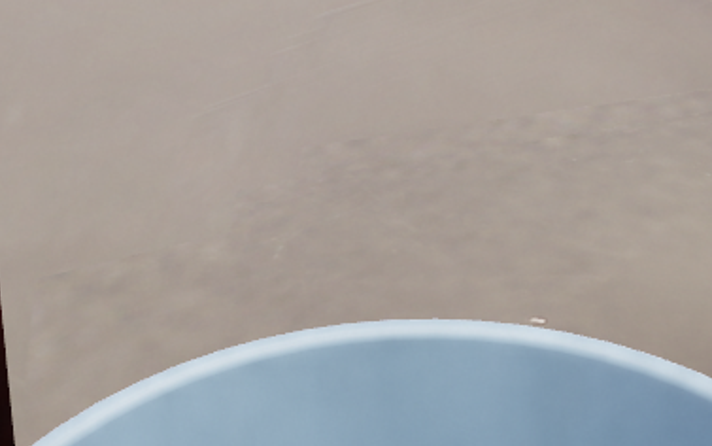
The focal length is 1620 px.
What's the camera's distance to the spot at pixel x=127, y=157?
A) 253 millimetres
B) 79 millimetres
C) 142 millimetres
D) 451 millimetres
D)
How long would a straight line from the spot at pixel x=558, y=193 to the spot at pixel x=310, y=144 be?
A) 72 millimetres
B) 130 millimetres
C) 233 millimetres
A)
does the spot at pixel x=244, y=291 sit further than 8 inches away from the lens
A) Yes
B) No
A)
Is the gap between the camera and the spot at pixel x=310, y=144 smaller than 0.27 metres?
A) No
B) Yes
A)
